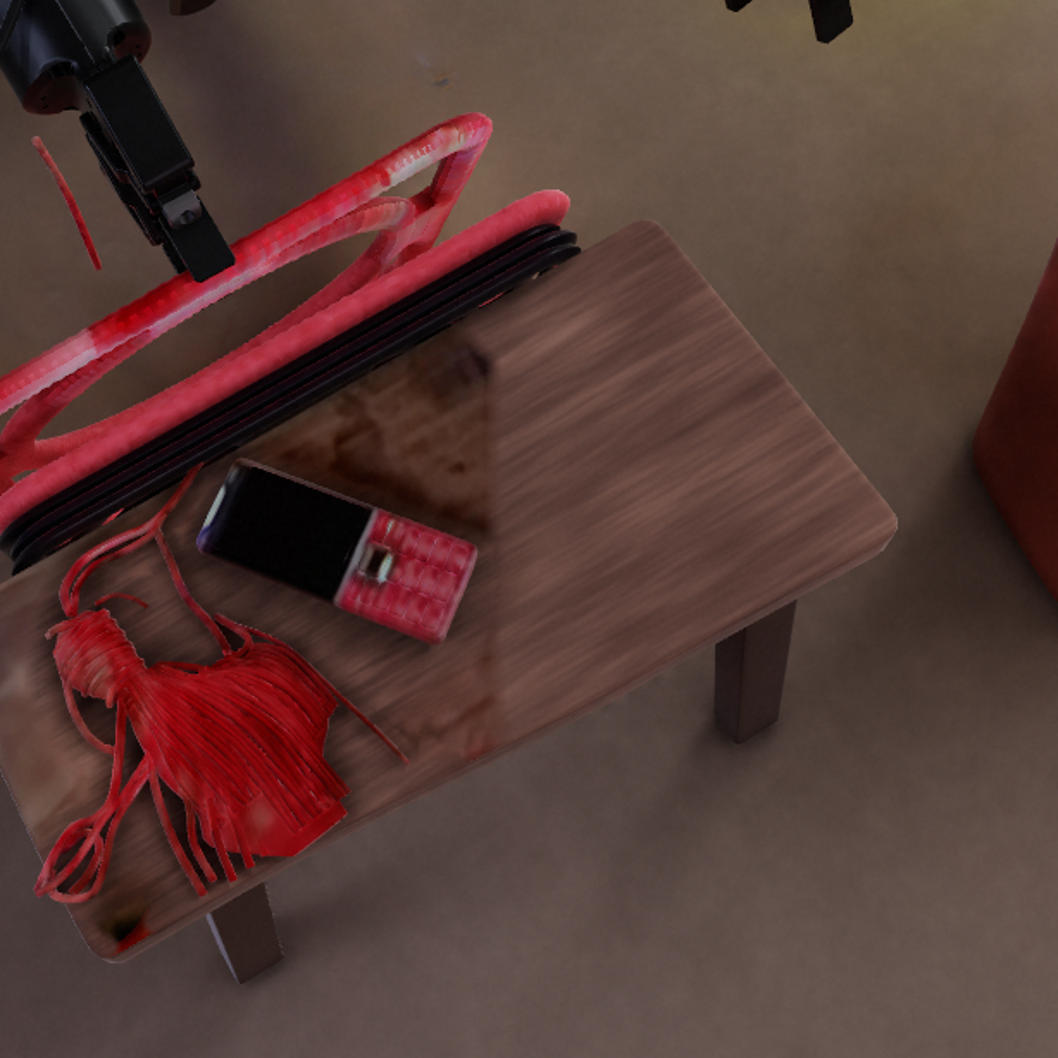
**Question:** Hey, how wide's the mobile phone?
[a] 13.8 cm
[b] 8.2 cm
[c] 4.9 cm
**Answer:** c

**Question:** How much length does the mobile phone have?
[a] 24.4 cm
[b] 12.0 cm
**Answer:** b

**Question:** What is the distance between the red string tassels at (x=199, y=729) and the wooden stool at (x=652, y=416), measured point to point?
[a] 25.6 cm
[b] 54.3 cm
**Answer:** a

